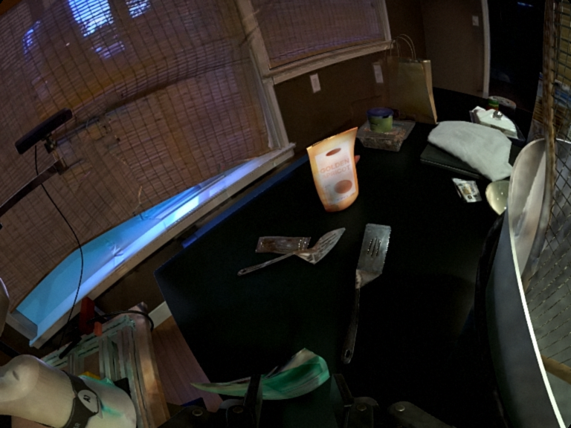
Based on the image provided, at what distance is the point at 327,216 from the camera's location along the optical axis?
0.608m

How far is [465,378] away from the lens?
0.434 ft

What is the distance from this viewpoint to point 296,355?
20.0cm

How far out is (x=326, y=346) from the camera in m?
0.373

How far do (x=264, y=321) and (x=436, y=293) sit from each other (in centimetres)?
33.4

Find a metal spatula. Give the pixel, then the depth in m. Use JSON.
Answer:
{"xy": [368, 270], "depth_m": 0.461}

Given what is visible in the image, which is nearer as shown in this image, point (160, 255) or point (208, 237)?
point (208, 237)

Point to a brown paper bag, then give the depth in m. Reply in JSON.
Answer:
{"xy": [410, 92], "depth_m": 0.789}

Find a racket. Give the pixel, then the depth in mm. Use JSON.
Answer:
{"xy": [549, 160], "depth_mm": 102}

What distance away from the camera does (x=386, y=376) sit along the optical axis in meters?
0.305

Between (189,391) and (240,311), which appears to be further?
(189,391)

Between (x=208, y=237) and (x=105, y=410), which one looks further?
(x=208, y=237)

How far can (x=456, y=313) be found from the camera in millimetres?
338

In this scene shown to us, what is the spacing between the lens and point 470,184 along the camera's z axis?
1.769 feet

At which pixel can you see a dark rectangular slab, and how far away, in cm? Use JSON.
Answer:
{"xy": [447, 161], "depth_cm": 61.2}

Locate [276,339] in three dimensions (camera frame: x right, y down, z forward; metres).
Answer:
(-0.016, 0.228, 0.405)

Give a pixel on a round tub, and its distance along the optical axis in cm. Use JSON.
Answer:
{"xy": [379, 111], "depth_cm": 73.4}

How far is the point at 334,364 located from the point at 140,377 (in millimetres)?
403

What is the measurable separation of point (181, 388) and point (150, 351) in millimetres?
860

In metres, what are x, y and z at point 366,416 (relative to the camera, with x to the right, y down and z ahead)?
(0.037, 0.091, 0.079)

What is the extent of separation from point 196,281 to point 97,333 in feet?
1.012

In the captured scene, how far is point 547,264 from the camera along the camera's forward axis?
152 millimetres
